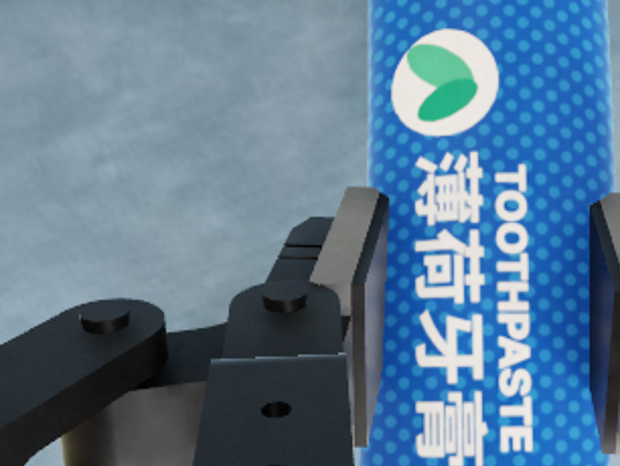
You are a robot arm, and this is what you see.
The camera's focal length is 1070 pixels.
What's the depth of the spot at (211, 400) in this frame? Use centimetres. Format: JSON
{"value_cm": 9.1}

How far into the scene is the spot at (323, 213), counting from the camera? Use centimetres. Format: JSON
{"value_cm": 24.6}

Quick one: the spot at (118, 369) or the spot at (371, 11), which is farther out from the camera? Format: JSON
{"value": "spot at (371, 11)"}

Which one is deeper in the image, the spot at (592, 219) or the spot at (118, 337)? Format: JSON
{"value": "spot at (592, 219)"}

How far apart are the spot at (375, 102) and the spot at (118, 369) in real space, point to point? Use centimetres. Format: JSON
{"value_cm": 6.4}

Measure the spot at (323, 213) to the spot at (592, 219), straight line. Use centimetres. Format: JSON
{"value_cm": 11.0}

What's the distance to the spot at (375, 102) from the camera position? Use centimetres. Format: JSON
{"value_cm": 15.7}

